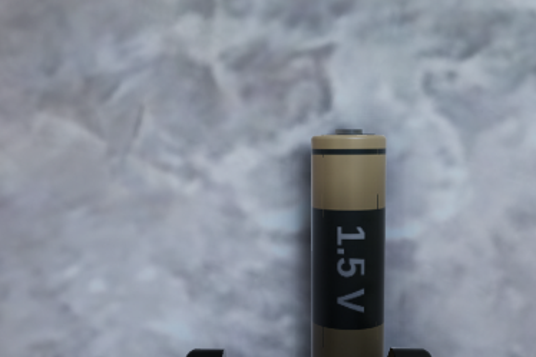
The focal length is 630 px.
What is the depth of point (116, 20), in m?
0.124
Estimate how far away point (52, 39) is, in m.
0.124
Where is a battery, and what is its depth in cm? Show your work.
Pixel: (361, 188)
Endpoints: (311, 264), (385, 264)
Apparent size = 385 - 311 = 74 px
Physical size ~ 1.4 cm
Depth = focal length * physical size / apparent size = 630 * 1.4 / 74 = 11.9 cm
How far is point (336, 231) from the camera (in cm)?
11.4
